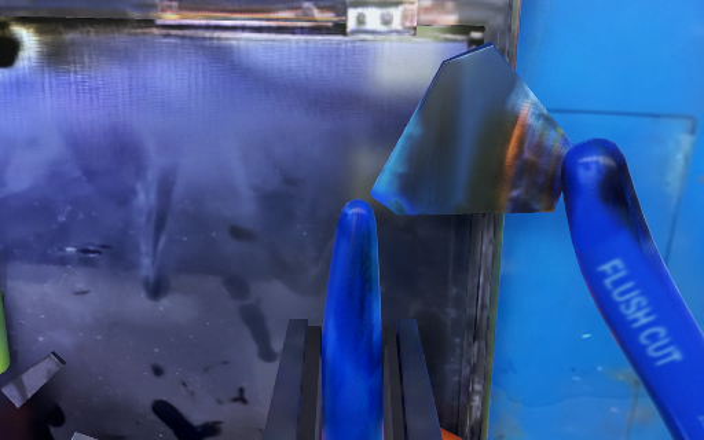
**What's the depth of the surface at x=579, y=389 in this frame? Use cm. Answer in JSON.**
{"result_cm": 18}

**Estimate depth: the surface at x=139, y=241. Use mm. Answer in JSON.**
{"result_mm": 171}

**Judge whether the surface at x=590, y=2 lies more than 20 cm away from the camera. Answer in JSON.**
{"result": false}

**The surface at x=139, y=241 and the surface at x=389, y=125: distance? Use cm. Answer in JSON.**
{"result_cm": 8}

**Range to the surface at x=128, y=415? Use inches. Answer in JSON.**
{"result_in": 8}

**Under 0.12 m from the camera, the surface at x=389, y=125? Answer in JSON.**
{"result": false}

